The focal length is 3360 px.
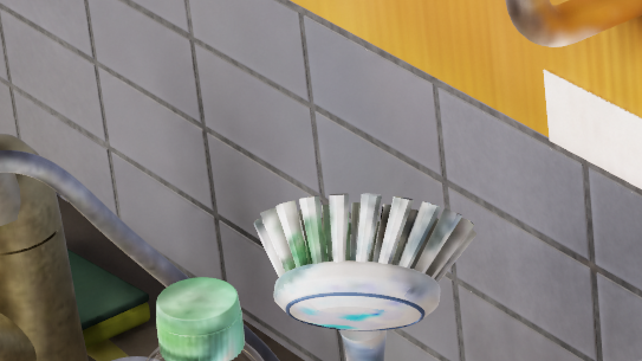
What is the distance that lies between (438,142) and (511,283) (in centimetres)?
6.6

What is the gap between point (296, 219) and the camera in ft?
3.96

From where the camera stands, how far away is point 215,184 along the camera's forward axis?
1.59 metres

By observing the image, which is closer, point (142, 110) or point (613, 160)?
point (613, 160)

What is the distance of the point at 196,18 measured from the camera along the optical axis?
154.8cm

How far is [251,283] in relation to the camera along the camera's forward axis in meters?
1.60

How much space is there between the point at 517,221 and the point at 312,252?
7.74 inches

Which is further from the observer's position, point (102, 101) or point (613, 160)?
point (102, 101)

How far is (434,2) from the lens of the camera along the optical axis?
76.6 cm

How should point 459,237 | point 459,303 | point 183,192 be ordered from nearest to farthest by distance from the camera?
point 459,237, point 459,303, point 183,192

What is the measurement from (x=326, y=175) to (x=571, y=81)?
2.523ft

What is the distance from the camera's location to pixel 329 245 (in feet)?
3.94

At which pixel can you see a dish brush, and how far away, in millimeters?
(367,274), 1188 millimeters

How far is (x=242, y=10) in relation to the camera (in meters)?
1.51

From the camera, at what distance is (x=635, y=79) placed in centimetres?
70.9

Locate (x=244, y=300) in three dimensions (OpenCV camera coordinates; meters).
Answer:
(-0.037, 0.057, 1.611)

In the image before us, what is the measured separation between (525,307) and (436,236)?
195 mm

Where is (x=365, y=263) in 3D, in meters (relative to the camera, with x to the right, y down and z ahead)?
(0.016, 0.029, 1.191)
